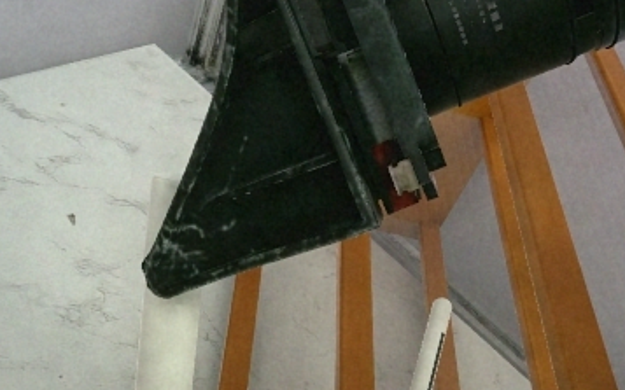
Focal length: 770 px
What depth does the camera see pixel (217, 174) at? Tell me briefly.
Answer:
24.2 centimetres.
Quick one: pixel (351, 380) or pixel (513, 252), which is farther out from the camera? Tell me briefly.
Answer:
It's pixel (513, 252).
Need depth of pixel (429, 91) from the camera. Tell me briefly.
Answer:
22.5 centimetres, roughly.
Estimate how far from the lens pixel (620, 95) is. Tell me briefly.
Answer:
Looks like 45.1 centimetres.
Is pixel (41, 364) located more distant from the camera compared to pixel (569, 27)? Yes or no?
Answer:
yes
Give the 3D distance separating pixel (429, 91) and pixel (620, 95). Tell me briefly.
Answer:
Looks like 27.4 centimetres.
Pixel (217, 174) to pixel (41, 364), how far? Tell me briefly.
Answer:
About 35.7 centimetres, straight-line.
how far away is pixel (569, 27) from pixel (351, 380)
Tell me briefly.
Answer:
Around 24.6 centimetres.
